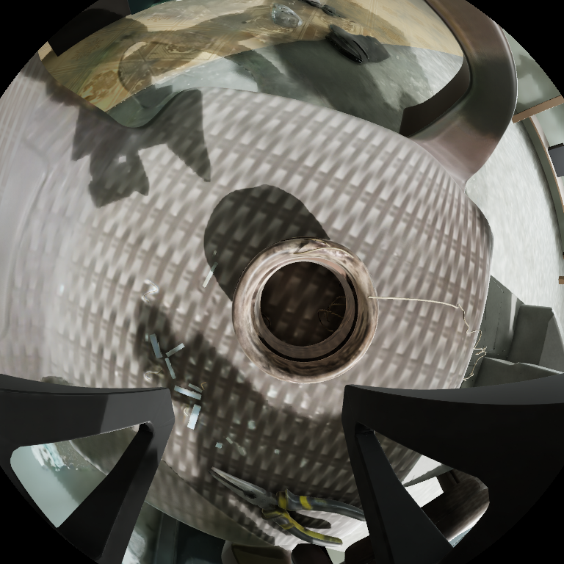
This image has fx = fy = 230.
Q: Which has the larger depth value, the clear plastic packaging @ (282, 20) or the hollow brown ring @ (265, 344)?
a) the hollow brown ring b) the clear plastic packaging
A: b
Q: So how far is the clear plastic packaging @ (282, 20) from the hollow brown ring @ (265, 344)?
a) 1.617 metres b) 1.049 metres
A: b
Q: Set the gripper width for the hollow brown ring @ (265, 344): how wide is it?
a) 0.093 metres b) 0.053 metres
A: a
